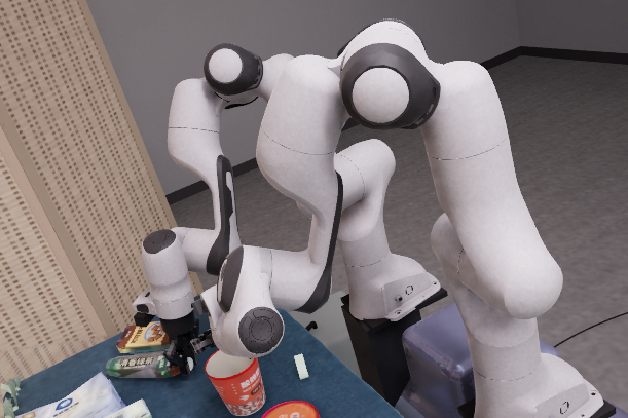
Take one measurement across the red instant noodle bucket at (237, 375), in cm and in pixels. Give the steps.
True size: about 9.7 cm
Edge pixels: (218, 392), (258, 367)
Size in pixels = sqrt((258 - 218)^2 + (392 - 367)^2) = 47 px
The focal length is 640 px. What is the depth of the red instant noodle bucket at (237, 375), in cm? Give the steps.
Depth = focal length * true size / size in pixels = 640 * 9.7 / 47 = 132.1 cm
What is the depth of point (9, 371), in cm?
176.6
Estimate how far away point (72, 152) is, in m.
1.786
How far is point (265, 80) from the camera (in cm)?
134.3
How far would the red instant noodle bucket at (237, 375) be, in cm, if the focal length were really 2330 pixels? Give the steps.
Depth = focal length * true size / size in pixels = 2330 * 9.7 / 47 = 480.9 cm
